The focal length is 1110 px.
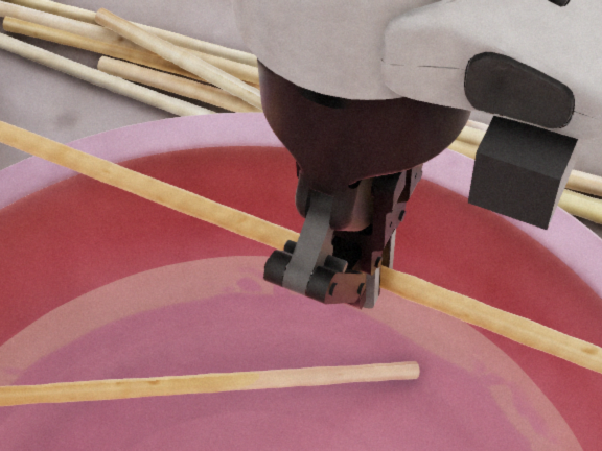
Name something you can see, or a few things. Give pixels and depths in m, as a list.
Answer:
- long pale stick (117, 392): 0.592 m
- bamboo stick (138, 186): 0.513 m

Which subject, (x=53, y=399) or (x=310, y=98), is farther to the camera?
(x=53, y=399)

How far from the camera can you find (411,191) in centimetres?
44.3

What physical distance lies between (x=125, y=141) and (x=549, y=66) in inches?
14.29

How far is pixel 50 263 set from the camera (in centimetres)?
63.8

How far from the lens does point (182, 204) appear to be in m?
0.507

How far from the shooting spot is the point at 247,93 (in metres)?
0.782

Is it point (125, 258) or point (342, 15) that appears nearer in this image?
point (342, 15)

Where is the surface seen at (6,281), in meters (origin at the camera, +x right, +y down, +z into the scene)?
(-0.168, 0.032, 0.627)

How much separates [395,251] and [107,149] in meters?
0.175

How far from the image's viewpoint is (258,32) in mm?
329

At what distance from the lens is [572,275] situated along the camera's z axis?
0.568 m

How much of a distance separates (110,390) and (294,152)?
262 mm

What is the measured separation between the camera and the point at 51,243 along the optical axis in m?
0.631

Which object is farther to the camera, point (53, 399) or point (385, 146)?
point (53, 399)

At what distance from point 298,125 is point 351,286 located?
0.283 ft

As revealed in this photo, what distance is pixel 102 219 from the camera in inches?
25.08

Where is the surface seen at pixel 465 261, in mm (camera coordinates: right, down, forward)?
(91, 20, 618)
